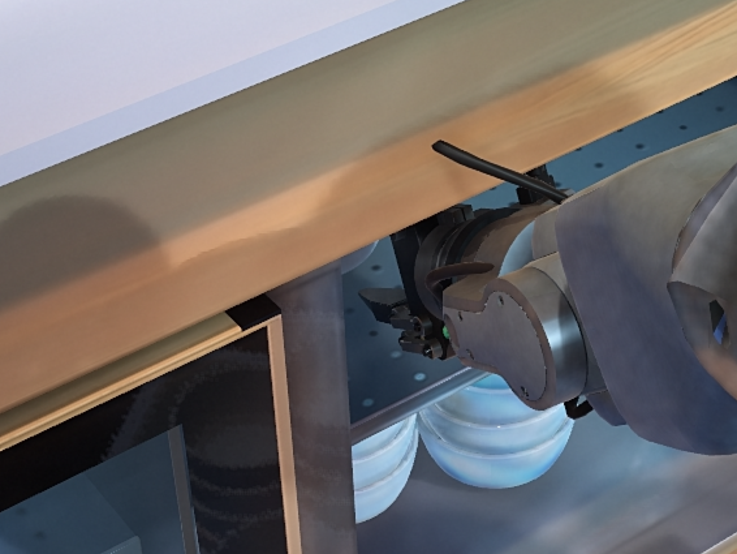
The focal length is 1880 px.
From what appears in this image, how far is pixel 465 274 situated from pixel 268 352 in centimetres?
9.7

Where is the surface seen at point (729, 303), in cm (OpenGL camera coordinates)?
(7.7, -0.6, -39.7)

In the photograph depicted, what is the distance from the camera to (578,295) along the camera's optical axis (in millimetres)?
674

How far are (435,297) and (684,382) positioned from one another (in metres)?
0.350

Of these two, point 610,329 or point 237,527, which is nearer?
point 610,329

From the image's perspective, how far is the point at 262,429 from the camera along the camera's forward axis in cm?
83.9

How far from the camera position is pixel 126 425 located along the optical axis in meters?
0.787

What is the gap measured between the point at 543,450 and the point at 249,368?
466 mm

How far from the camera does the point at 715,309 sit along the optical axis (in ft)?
1.330

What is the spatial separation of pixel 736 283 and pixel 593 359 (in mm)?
351

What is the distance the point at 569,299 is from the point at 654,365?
0.536ft

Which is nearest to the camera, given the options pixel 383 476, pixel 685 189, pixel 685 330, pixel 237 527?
pixel 685 330

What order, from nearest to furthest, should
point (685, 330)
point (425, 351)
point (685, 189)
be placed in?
1. point (685, 330)
2. point (685, 189)
3. point (425, 351)

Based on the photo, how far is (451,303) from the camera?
31.94 inches

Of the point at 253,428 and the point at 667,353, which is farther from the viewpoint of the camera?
the point at 253,428

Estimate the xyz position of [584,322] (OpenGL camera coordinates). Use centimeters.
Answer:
(7.9, -1.7, -68.4)

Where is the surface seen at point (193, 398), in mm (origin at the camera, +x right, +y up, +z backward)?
(-75, -52, -802)

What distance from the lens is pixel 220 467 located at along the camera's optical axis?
32.90 inches

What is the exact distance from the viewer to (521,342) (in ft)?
2.467

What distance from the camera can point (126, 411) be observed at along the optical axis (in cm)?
78.2

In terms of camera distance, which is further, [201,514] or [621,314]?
[201,514]

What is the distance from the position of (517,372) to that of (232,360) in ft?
0.413

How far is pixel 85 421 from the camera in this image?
771mm
